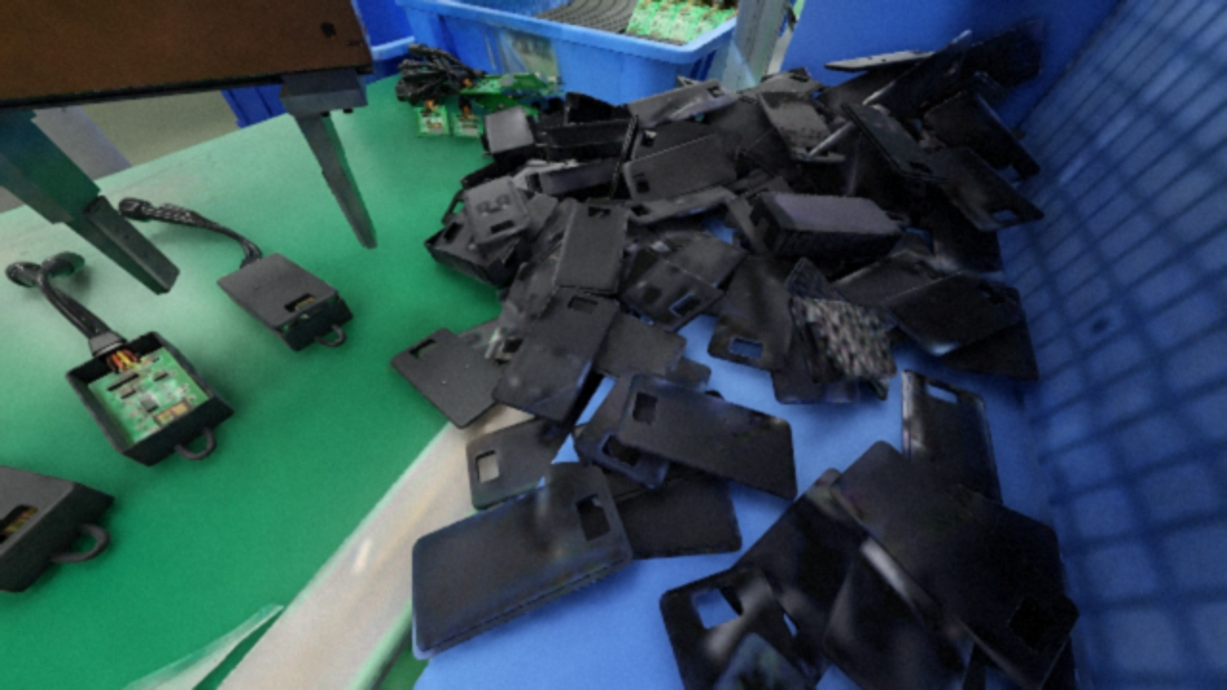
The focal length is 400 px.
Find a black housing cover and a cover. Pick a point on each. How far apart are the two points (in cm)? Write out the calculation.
Black housing cover: pixel (463, 391), depth: about 19.3 cm
Cover: pixel (898, 652), depth: about 11.4 cm
Offset across the image: about 16.9 cm
Depth offset = 19.3 - 11.4 = 7.9 cm
Total distance = sqrt(offset across the image^2 + depth offset^2) = sqrt(16.9^2 + 7.9^2) = 18.7 cm
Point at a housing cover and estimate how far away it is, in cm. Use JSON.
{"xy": [551, 376], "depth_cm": 16.9}
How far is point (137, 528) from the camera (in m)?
0.16
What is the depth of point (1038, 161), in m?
0.25
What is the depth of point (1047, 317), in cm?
19.0
